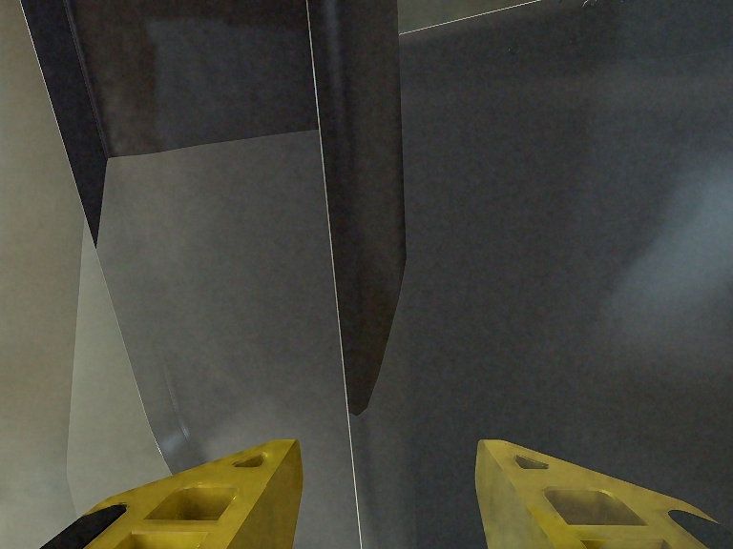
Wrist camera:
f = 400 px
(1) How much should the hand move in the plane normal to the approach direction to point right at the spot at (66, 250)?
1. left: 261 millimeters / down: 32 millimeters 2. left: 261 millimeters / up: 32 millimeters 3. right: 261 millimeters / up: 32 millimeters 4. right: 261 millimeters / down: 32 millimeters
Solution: 1.
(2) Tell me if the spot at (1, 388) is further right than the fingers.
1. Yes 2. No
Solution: 2.
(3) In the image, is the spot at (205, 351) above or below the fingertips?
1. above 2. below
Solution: 1.
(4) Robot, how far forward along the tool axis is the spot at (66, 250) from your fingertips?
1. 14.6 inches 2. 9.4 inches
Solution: 2.
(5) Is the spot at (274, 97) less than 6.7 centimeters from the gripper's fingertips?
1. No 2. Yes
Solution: 1.
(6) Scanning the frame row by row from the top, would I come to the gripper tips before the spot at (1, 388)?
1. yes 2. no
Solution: 2.
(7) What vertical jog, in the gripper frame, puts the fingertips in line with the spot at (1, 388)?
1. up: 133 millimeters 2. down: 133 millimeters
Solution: 2.
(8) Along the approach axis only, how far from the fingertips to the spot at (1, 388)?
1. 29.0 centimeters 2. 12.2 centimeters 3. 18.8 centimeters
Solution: 3.
